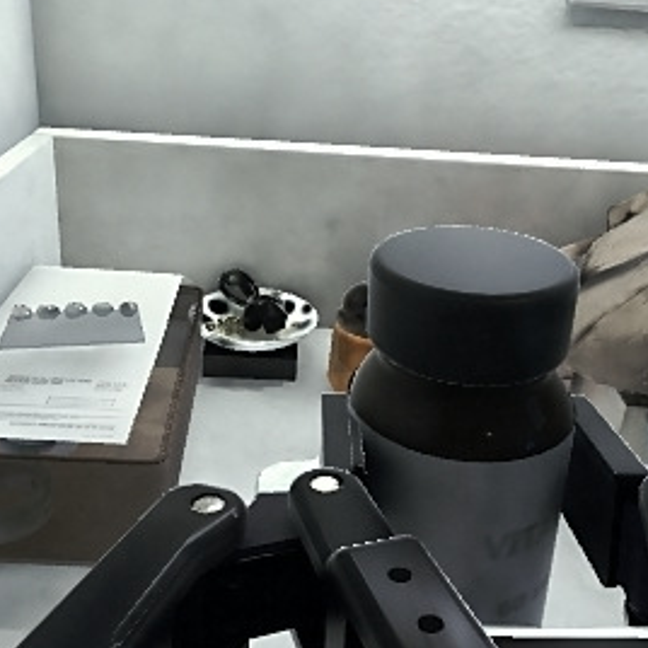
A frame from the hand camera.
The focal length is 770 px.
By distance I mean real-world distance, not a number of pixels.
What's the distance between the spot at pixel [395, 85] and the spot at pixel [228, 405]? roughly 27.4cm
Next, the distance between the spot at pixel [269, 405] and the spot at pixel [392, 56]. roughly 27.8cm
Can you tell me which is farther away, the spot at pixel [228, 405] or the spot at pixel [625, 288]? the spot at pixel [228, 405]
